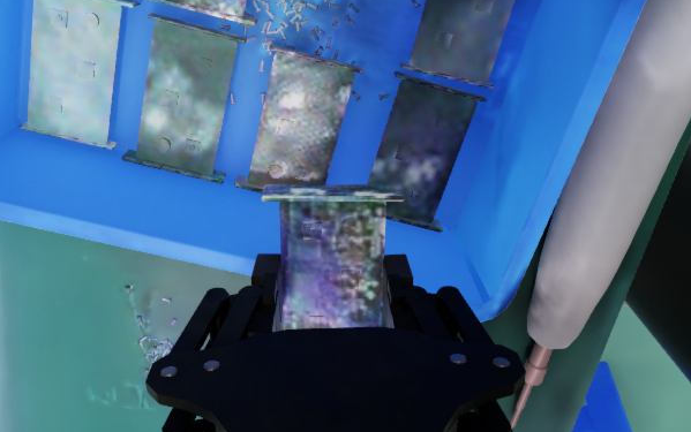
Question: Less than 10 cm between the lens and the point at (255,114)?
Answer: no

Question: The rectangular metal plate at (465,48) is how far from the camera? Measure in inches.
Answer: 10.5 in from the camera.

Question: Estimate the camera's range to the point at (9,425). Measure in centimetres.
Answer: Its depth is about 35.5 cm.

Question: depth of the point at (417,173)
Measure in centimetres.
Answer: Around 28.9 cm.

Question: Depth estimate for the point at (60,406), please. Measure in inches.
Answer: Roughly 13.8 in from the viewpoint.

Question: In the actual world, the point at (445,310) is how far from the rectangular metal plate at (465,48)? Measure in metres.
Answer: Somewhere around 0.125 m.

